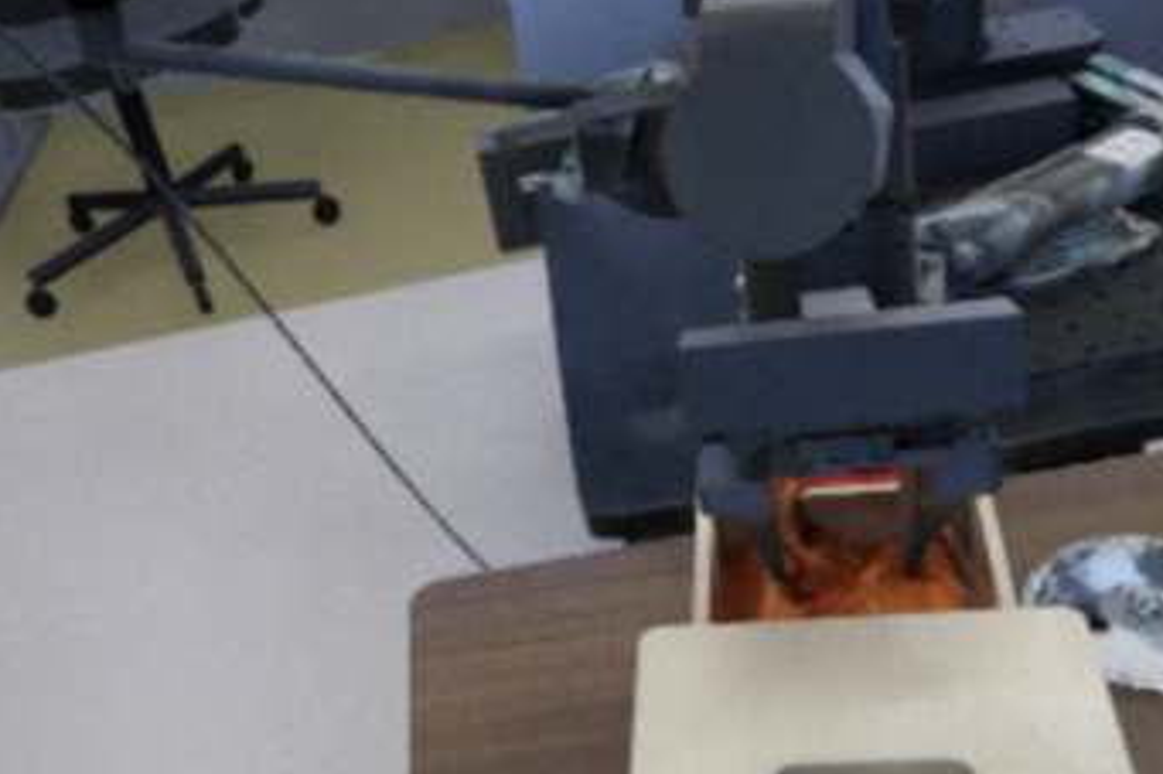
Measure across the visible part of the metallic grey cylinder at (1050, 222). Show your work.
Real size ≈ 7.1 cm
Opposite edges: (1025, 170), (1078, 279)
Apparent size = √((1078 − 1025)² + (279 − 170)²) = 121 px
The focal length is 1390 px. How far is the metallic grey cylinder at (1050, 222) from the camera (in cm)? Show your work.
Distance from the camera = focal length × real size / apparent size = 1390 × 7.1 / 121 = 81.6 cm
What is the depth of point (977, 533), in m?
0.540
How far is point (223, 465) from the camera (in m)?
2.200
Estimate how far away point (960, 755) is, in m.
0.422
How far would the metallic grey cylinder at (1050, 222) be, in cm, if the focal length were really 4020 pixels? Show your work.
Distance from the camera = focal length × real size / apparent size = 4020 × 7.1 / 121 = 235.9 cm
